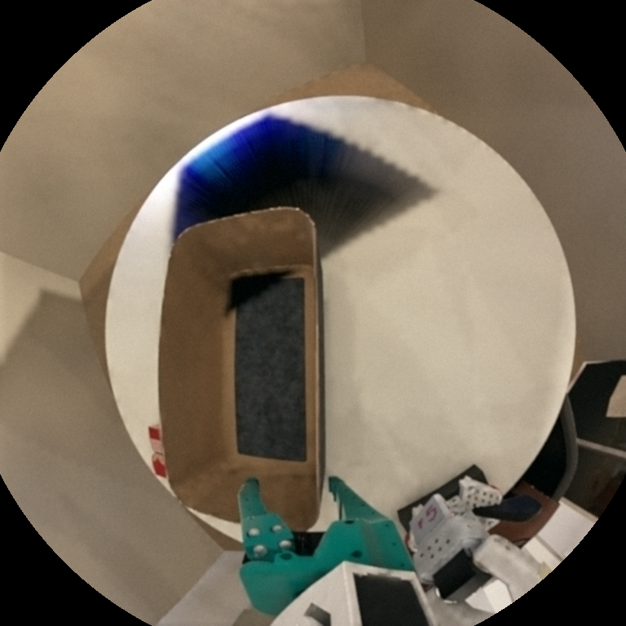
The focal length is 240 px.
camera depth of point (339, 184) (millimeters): 278
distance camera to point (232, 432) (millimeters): 237
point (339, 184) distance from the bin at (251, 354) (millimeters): 232
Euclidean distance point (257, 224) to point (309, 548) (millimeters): 217
